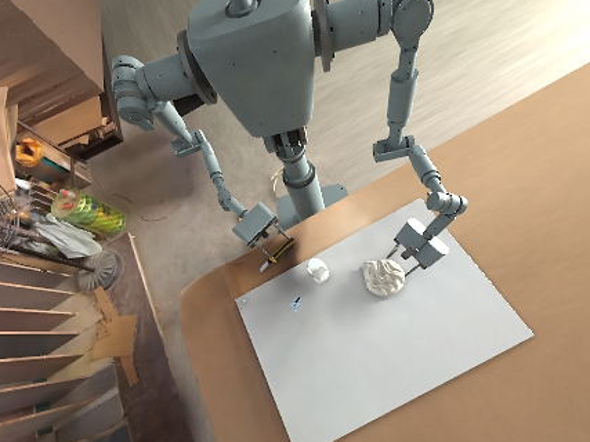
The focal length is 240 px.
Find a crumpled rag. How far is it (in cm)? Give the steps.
Location: (387, 279)
Endpoints: (365, 277), (404, 277)
Size in pixels = 404 - 365 = 39 px
True size ≈ 14.4 cm
Depth = focal length * true size / size in pixels = 240 * 14.4 / 39 = 88.6 cm
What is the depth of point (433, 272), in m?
0.929
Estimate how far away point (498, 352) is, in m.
0.815
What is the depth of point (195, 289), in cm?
117.4
